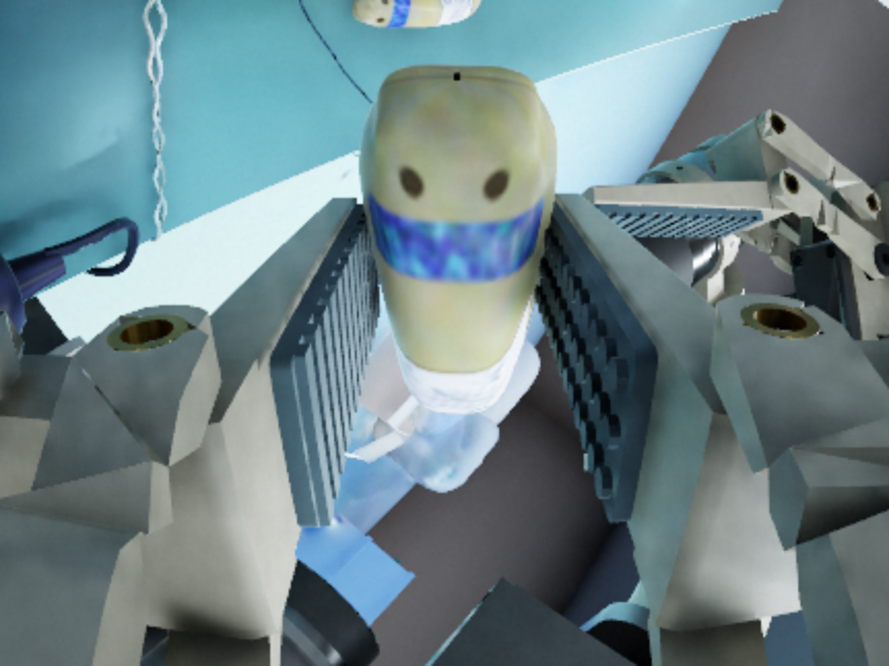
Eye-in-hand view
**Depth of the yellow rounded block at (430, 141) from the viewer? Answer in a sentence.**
Along the camera's viewing axis, the yellow rounded block at (430, 141) is 76 mm out.

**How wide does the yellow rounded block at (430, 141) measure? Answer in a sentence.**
The yellow rounded block at (430, 141) has a width of 24 mm.

